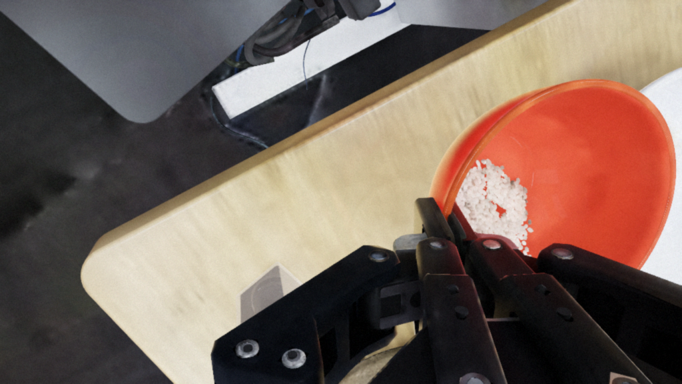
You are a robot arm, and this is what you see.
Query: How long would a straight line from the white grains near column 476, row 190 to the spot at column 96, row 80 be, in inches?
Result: 9.0 inches
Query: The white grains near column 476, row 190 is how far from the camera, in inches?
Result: 8.1 inches
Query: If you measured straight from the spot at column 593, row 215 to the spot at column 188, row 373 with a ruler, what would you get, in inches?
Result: 10.2 inches
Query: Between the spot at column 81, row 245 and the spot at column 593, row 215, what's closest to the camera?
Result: the spot at column 593, row 215
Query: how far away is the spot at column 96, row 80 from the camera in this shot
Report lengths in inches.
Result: 10.3 inches
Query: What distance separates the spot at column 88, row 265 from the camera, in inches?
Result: 9.6 inches
